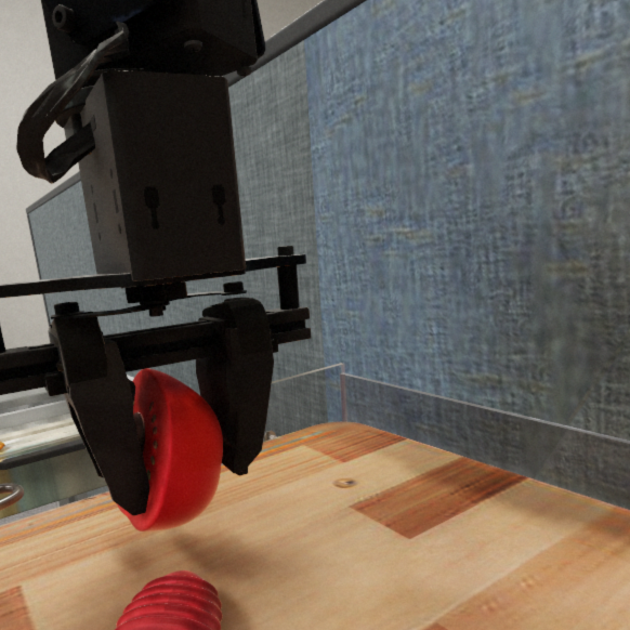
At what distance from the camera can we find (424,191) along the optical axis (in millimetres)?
315

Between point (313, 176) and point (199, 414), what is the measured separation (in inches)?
10.64

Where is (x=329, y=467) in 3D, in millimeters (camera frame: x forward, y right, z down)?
(226, 6, 68)

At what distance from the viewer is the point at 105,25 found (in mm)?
125

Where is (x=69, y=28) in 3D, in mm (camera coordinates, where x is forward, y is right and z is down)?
(128, -57, -65)

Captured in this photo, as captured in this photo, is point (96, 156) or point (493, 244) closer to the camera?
point (96, 156)

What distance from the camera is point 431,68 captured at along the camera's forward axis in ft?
0.996

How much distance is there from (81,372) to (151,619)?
6.4 cm

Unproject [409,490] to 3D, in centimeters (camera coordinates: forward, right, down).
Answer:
(20.0, 3.6, 6.9)

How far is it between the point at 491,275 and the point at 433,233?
0.044 metres

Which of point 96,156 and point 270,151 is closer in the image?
point 96,156

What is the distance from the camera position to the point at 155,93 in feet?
0.390

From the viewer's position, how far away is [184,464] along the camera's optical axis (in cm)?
13.7

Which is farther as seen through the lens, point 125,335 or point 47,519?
point 47,519

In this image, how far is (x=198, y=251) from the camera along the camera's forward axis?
126mm

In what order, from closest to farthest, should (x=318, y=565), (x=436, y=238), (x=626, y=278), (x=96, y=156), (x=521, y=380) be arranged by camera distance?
(x=96, y=156) < (x=318, y=565) < (x=626, y=278) < (x=521, y=380) < (x=436, y=238)

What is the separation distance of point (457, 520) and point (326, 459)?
0.072 meters

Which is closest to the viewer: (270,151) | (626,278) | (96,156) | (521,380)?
(96,156)

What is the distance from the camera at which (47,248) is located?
1109 mm

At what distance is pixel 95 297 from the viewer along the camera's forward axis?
0.874m

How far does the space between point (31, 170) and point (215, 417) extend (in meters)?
0.084

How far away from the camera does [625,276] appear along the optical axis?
0.783 feet

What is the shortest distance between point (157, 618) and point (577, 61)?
0.858 ft
